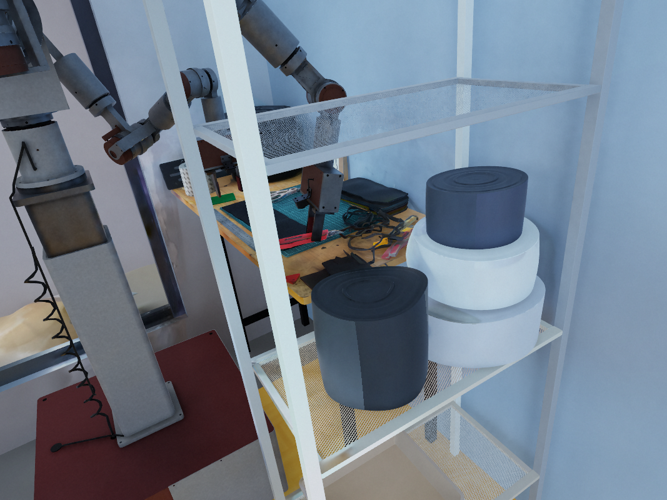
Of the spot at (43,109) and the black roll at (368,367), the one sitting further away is the spot at (43,109).
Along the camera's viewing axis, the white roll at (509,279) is 77.0cm out.
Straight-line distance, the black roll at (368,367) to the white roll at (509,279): 29.4cm.
